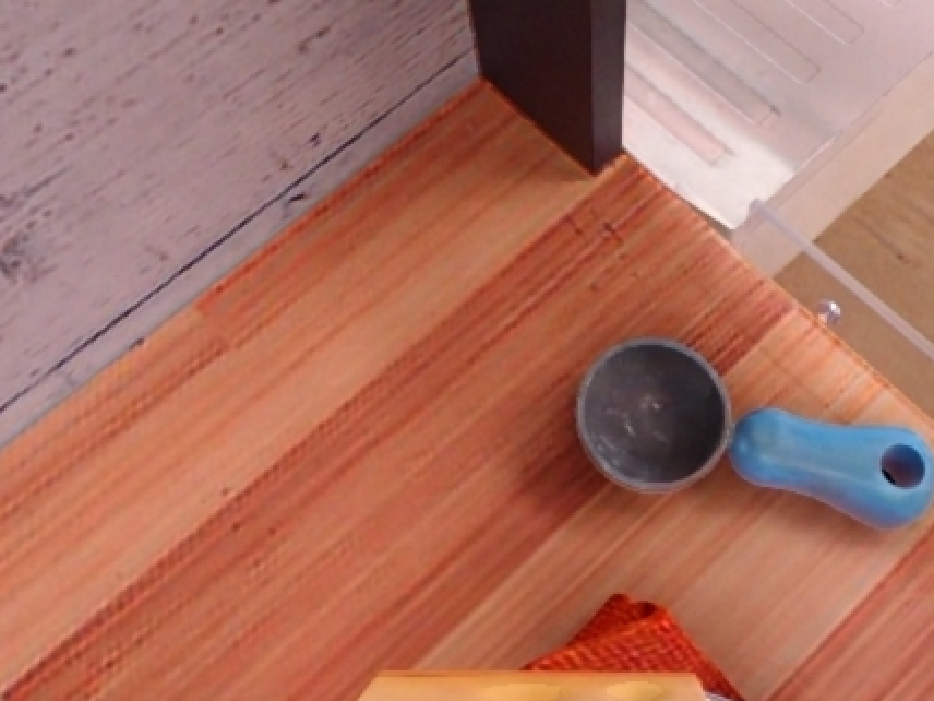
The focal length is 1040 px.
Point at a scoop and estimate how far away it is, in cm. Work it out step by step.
Pixel: (649, 409)
Edge pixels: (580, 388), (920, 515)
Span in the image = sqrt((920 - 580)^2 + (515 - 388)^2) = 363 px
True span: about 8.2 cm
Depth = focal length * true span / span in the image = 1040 * 8.2 / 363 = 23.5 cm
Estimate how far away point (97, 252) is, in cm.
23.4
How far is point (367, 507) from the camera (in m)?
0.252
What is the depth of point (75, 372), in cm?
25.9
